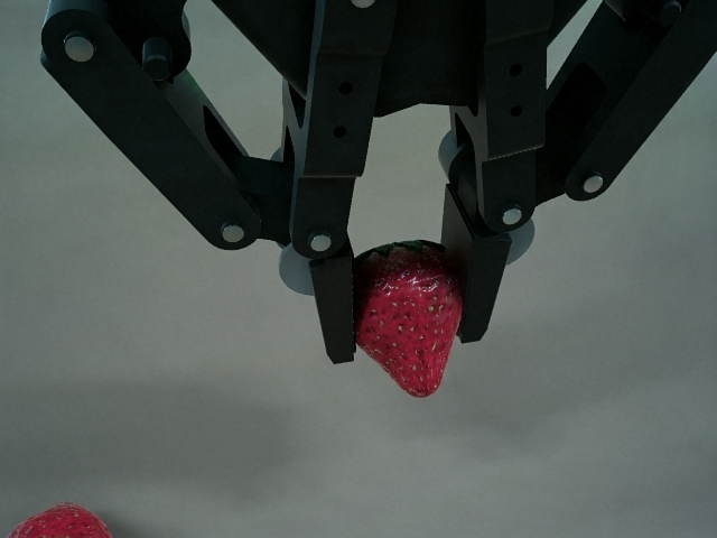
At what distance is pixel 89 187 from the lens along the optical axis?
341 millimetres

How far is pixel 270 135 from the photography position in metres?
0.379

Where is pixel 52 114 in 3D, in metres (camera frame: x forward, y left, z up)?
(0.385, 0.161, 0.081)

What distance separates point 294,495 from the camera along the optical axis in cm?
23.1

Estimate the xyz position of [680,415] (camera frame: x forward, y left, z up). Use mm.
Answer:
(259, -114, -52)

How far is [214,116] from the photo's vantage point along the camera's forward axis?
0.157 m

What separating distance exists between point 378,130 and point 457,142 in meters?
0.216

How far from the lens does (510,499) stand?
232 mm

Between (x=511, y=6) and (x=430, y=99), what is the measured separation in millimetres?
26

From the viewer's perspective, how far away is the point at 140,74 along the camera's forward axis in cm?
12.7

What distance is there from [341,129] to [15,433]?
173 mm

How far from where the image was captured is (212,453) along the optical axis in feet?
0.790

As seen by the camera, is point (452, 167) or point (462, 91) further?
point (452, 167)

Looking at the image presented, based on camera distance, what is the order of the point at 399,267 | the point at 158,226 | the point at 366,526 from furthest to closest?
the point at 158,226 → the point at 366,526 → the point at 399,267

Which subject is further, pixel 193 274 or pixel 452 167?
pixel 193 274

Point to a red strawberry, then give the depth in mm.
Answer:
[413, 305], 178 mm

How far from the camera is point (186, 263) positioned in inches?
12.05

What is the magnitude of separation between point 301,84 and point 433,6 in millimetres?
28
